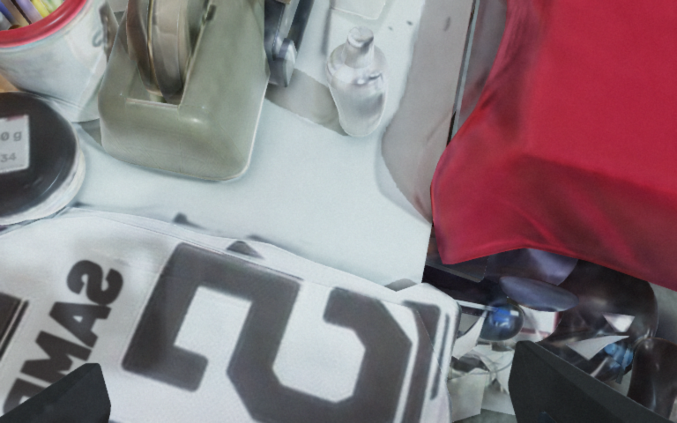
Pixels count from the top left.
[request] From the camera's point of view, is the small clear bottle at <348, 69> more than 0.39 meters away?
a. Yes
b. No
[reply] b.
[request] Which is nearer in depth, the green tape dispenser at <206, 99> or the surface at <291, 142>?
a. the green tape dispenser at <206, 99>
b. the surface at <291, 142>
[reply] a.
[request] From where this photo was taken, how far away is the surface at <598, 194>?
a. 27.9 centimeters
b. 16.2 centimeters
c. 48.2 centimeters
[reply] a.
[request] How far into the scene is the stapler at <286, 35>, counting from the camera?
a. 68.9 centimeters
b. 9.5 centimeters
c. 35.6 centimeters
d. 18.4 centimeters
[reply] c.
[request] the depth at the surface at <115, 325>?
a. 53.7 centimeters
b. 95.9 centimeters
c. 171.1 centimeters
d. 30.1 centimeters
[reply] d.
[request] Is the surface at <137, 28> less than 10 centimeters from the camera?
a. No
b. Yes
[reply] a.
